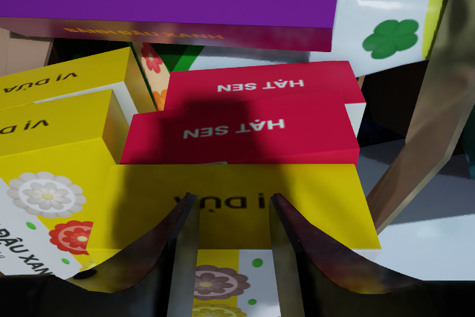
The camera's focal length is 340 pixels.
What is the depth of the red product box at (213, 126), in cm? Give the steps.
True size ≈ 13.5 cm
Edges: (130, 125), (352, 128)
Apparent size = √((352 - 130)² + (128 - 125)²) = 222 px
Depth = focal length × true size / apparent size = 340 × 13.5 / 222 = 20.7 cm
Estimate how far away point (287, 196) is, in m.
0.173
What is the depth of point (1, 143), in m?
0.208
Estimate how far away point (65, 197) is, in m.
0.229
